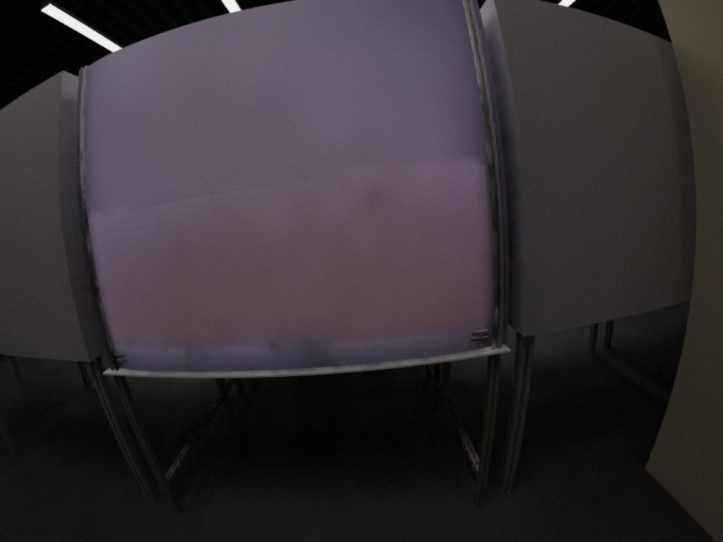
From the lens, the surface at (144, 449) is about 954 mm away.
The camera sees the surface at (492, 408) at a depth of 947 mm.
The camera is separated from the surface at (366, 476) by 1289 mm.
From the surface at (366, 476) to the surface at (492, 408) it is 684 mm.
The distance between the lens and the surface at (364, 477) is 1281 mm.
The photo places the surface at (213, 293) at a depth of 850 mm.
